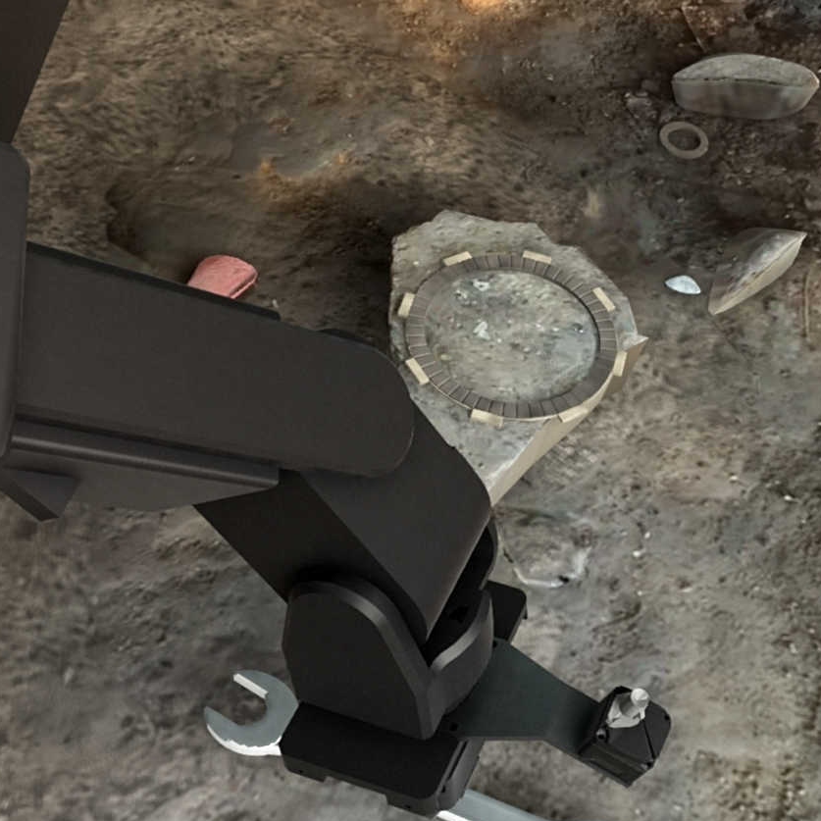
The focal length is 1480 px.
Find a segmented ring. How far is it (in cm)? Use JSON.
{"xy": [459, 263], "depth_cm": 81.4}
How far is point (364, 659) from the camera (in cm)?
50.9
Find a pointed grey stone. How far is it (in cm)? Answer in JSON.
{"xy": [752, 268], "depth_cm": 90.5}
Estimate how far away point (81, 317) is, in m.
0.389
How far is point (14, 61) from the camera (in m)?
0.804
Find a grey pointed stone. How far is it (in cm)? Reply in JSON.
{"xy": [710, 86], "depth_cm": 97.3}
